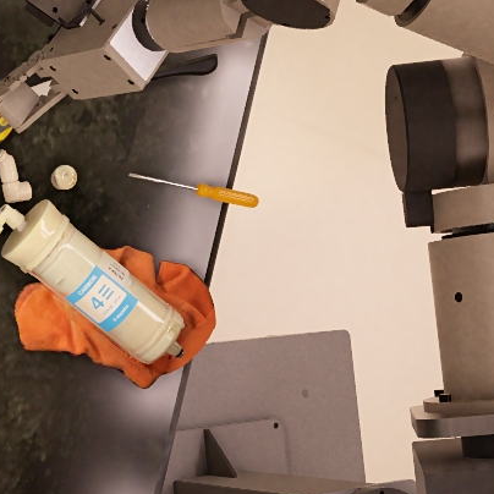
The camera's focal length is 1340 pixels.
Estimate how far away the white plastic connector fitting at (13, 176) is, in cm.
120.3
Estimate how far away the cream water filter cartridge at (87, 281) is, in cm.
123.6
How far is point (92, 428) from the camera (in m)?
1.216
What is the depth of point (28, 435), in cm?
119.1
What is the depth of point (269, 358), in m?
1.985
